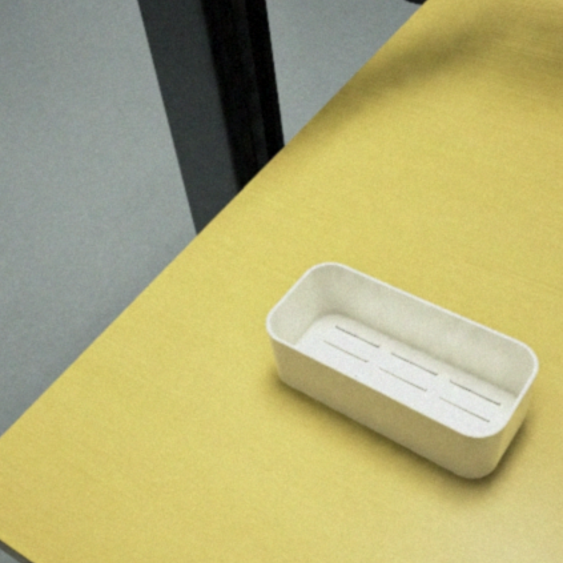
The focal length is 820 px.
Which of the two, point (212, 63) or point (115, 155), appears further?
point (115, 155)

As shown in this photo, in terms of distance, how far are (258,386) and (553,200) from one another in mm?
269

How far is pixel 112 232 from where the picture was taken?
5.563 ft

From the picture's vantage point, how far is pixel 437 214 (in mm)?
615

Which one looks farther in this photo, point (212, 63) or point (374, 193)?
point (212, 63)

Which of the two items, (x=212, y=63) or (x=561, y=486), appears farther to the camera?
(x=212, y=63)

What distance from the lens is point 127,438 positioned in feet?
1.668

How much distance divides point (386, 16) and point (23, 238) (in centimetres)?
112.1

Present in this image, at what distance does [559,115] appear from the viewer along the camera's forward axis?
2.236ft

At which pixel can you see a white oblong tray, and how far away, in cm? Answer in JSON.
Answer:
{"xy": [358, 321], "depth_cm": 54.6}

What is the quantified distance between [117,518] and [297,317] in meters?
0.163

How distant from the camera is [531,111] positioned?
68.9 centimetres

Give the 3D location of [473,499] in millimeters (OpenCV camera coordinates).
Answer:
(107, 122, 455)

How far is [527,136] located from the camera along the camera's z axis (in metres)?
0.667

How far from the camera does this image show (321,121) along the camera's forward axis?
2.329 feet

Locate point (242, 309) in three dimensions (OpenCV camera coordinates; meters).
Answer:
(-0.027, 0.019, 0.571)

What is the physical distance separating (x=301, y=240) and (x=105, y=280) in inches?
41.46

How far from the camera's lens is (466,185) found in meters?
0.634
